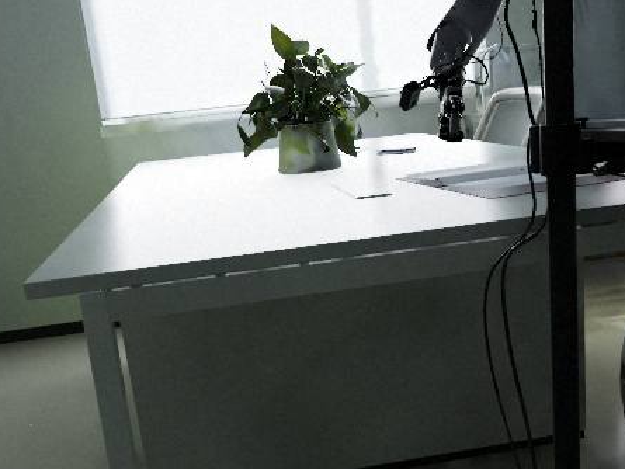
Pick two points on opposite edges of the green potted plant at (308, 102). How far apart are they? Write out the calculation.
Physical size ≈ 36.1 cm
Opposite edges: (284, 173), (326, 54)
Apparent size = sqrt((326 - 284)^2 + (173 - 54)^2) = 126 px
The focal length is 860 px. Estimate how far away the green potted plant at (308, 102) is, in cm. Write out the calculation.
Distance = focal length * physical size / apparent size = 860 * 36.1 / 126 = 246.4 cm
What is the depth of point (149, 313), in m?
1.252
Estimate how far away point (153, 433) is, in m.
2.063
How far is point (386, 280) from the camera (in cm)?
130.3
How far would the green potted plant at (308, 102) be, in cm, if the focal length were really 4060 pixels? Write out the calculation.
Distance = focal length * physical size / apparent size = 4060 * 36.1 / 126 = 1163.2 cm
